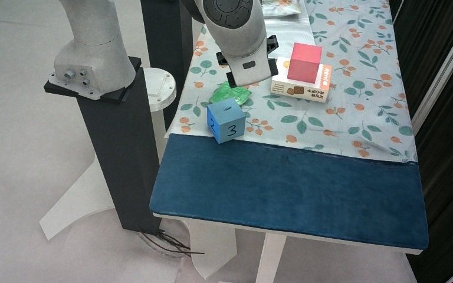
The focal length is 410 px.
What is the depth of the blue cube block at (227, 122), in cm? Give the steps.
True size ≈ 9.4 cm
Edge pixels: (220, 100), (232, 138)
Size in pixels = √((232 - 220)² + (138 - 100)²) = 40 px
Depth = focal length · true size / size in pixels = 410 · 9.4 / 40 = 96.3 cm
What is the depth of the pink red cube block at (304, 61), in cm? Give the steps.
True size ≈ 9.3 cm
Edge pixels: (301, 81), (308, 44)
Size in pixels = √((308 - 301)² + (81 - 44)²) = 38 px
Depth = focal length · true size / size in pixels = 410 · 9.3 / 38 = 100.3 cm
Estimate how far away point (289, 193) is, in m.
0.88
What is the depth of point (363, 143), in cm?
97.4
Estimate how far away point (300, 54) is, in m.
1.01
